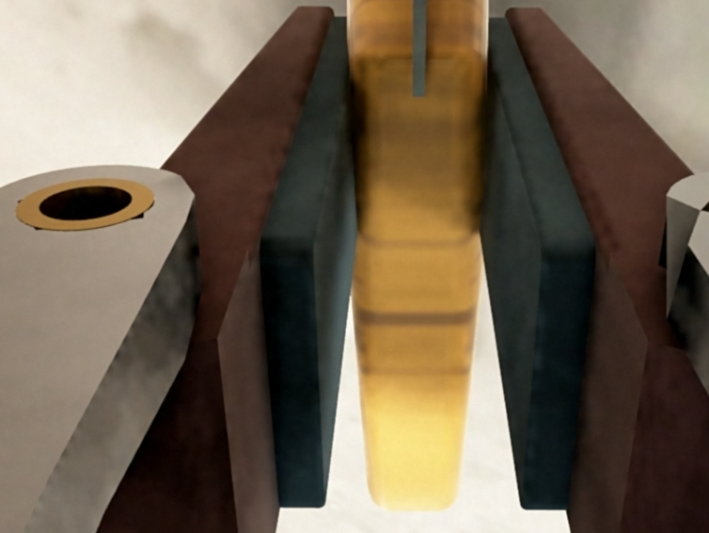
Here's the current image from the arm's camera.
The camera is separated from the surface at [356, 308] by 11.3 cm.
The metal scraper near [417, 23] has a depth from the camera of 7.2 cm.
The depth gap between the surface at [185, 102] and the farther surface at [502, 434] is 3.8 cm.
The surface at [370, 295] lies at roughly 10.9 cm from the camera.
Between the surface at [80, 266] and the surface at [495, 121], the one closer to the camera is the surface at [80, 266].
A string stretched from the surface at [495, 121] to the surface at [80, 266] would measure 5.2 cm.
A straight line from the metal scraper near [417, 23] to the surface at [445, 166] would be 1.9 cm long.
